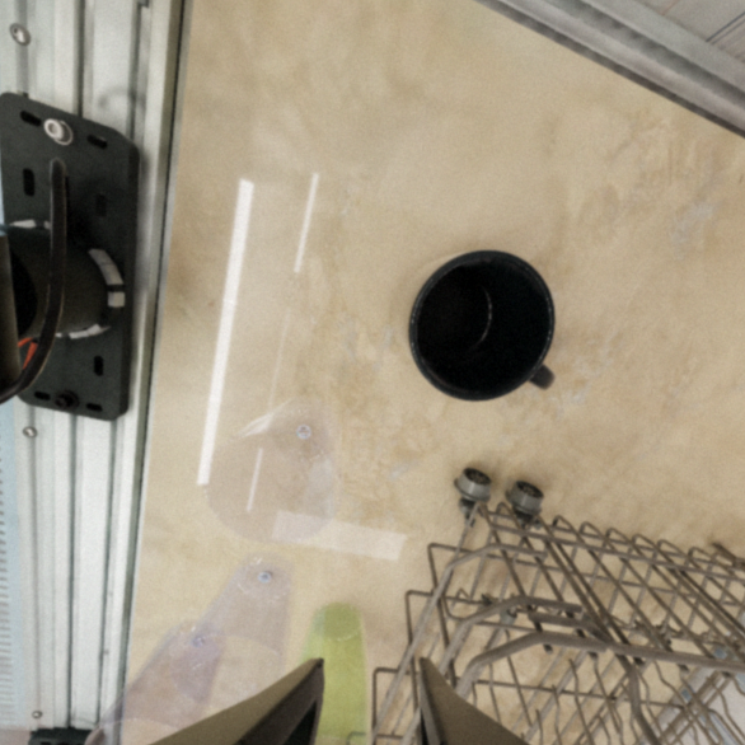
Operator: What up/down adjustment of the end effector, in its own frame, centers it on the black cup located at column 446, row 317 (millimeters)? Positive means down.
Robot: -169
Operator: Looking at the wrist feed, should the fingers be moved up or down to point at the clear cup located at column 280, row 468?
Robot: up
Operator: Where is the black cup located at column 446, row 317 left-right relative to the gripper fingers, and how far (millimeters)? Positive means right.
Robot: 43
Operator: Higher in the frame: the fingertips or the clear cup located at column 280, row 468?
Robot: the clear cup located at column 280, row 468
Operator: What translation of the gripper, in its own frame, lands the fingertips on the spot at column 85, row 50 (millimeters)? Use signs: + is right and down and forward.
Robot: (-184, -314, 64)
